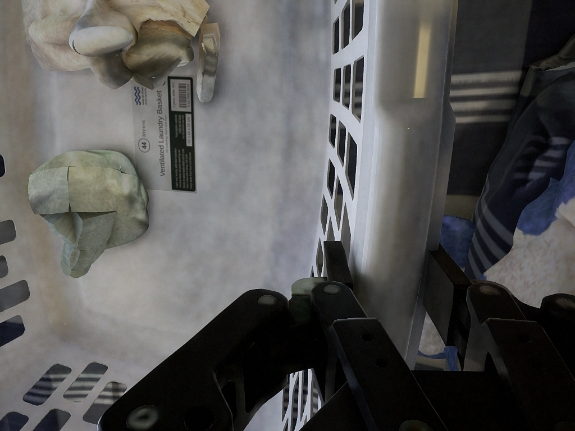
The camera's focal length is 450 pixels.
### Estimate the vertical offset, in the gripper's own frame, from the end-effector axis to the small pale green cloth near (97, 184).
down 2.5 centimeters

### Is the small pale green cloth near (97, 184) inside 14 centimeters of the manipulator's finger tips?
no

